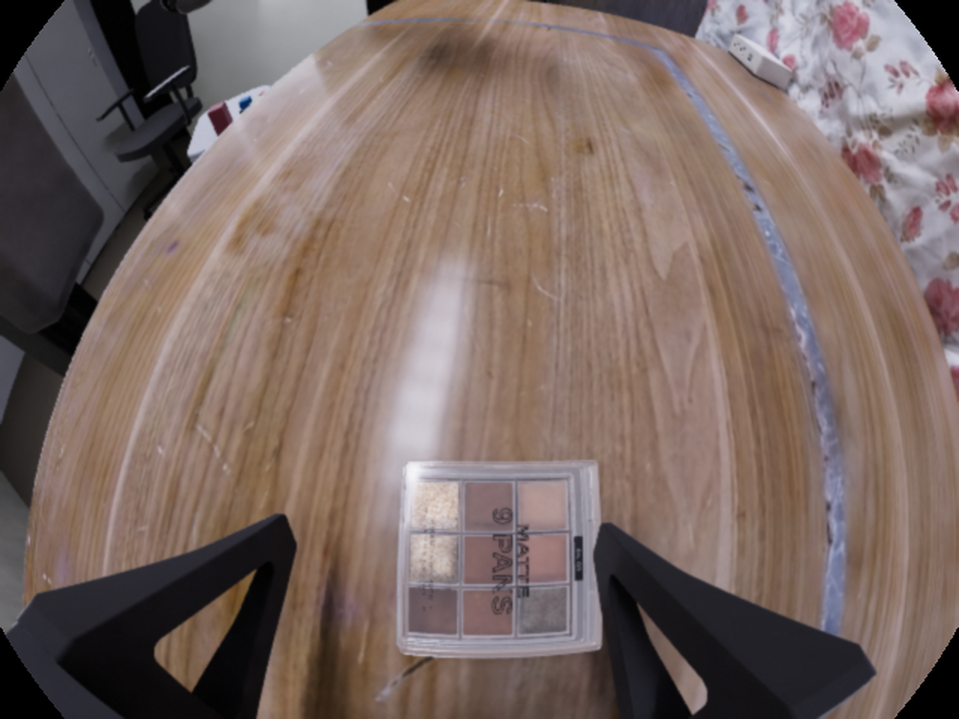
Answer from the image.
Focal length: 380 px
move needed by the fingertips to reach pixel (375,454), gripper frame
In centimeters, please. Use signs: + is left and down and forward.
2.8, -0.1, 4.4
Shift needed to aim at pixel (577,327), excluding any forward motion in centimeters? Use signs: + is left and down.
-5.5, -4.0
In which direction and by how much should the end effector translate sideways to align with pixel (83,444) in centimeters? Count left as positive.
21.9
